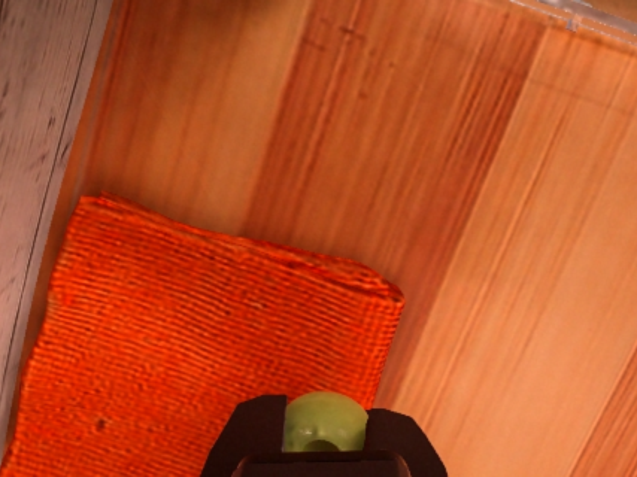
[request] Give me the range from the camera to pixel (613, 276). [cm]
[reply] 21.5 centimeters
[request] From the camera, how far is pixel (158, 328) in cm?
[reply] 22.1 centimeters
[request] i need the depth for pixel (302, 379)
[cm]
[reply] 22.0 centimeters
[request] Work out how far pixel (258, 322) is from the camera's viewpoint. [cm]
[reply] 21.6 centimeters
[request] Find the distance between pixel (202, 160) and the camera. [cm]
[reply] 21.5 centimeters
